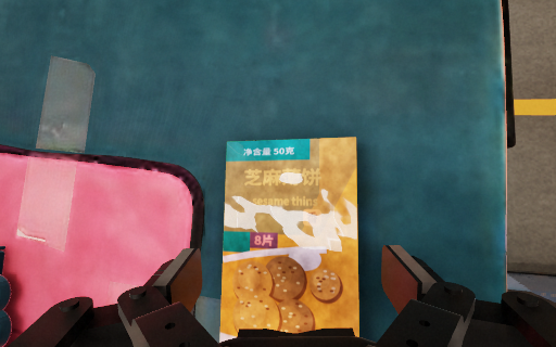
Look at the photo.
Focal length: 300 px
How much do I need to move up or down, in my own frame, to center the gripper on the spot at pixel (359, 61)? (in mm) Use signs: + is up.
Answer:
+112
How far is the spot at pixel (359, 61) in front of your fingers, counting only the gripper's forward direction? (in mm)
Answer:
85
How far away along the pointing direction is the spot at pixel (247, 242) from the gripper fingertips? (in mm)
Answer:
43
